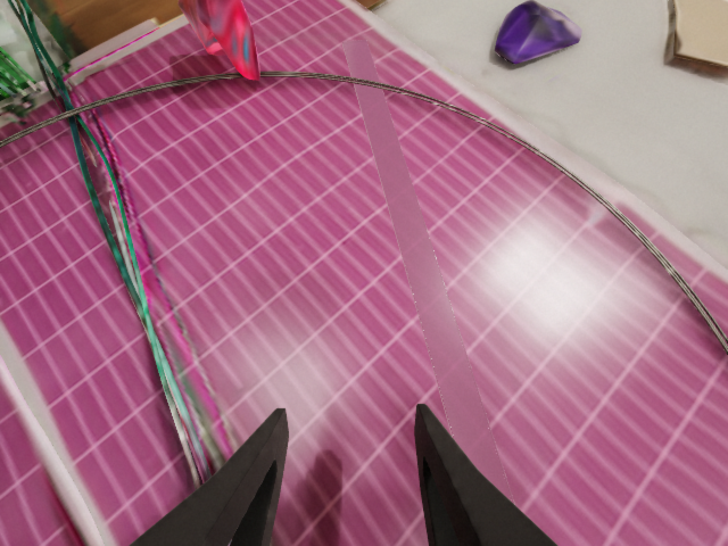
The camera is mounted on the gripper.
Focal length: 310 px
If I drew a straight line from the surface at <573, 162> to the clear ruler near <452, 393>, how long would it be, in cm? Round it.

17

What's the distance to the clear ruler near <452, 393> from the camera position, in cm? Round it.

15

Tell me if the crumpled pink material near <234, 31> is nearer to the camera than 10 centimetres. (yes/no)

No.

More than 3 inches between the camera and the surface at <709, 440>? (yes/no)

Yes.

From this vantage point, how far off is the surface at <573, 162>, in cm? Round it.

21

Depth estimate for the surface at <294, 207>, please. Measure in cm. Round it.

19

